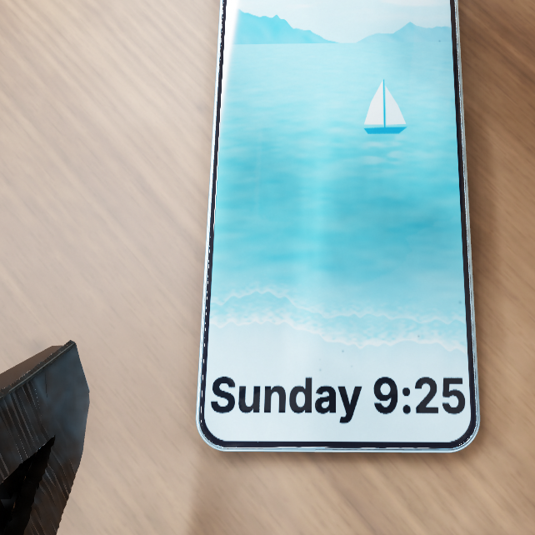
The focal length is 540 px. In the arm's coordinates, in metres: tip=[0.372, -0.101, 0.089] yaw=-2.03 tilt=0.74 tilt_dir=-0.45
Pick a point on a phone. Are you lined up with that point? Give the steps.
Phone: at (328, 38)
Where the gripper would land if lowered vertically: (348, 364)
Gap right in the picture: about -0.006 m
Gap up in the picture: about 0.091 m
Picture right, in the arm's axes = (cos(yaw), sin(yaw)) = (cos(-2.03), sin(-2.03)) = (-0.443, -0.896)
Picture up, in the arm's axes = (-sin(yaw), cos(yaw)) = (0.896, -0.443)
Move = gap right * picture right + gap up * picture up = -0.006 * (-0.443, -0.896) + 0.091 * (0.896, -0.443) = (0.084, -0.035) m
Goal = tip + move = (0.372, -0.101) + (0.084, -0.035) = (0.456, -0.136) m
Distance to move = sqrt(0.084^2 + (-0.035)^2) = 0.091 m
Lined up (within 0.02 m)? 0.091 >= 0.02, so no
